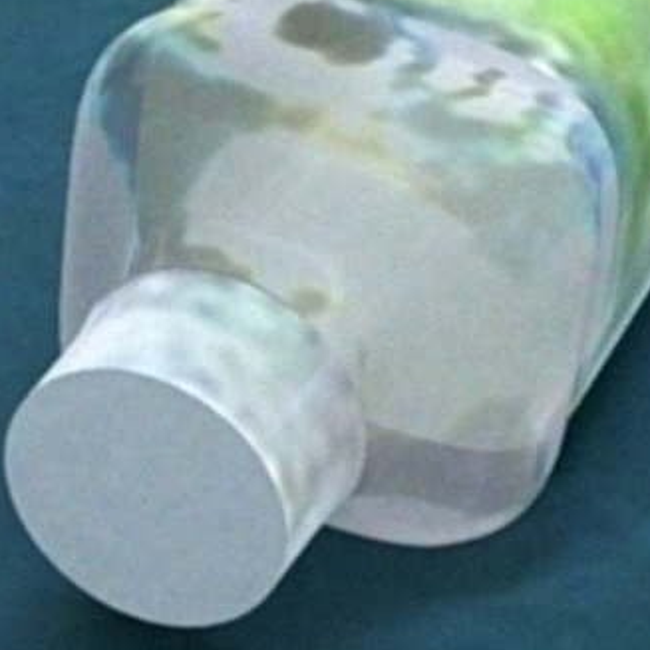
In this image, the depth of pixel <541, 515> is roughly 390 millimetres.
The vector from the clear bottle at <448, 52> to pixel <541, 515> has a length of 57 millimetres.
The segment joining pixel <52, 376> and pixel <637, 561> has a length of 80 millimetres.
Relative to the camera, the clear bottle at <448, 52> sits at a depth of 366 millimetres.
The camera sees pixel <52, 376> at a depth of 339 millimetres.
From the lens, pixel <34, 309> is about 412 millimetres away.
